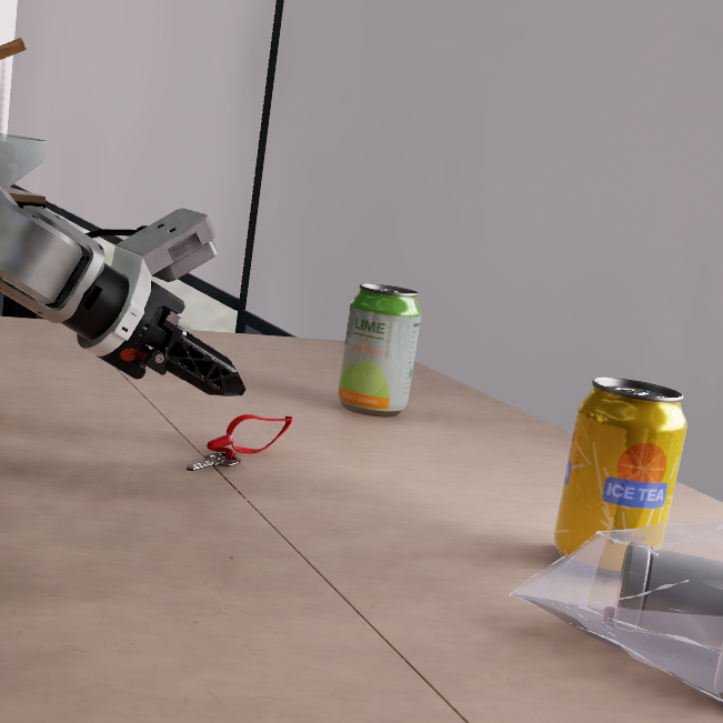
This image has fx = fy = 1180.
Depth order question: does the point at (393, 474) come after the point at (221, 293) going away from the camera? Nope
What depth would a depth sensor at the camera report for the red keychain at (224, 441) (millimeters)? Just the number. 879
Depth reading at the point at (530, 646) (millimeters)? Just the number. 602
Is the separation between the point at (379, 427) and the camera under 2000mm? Yep
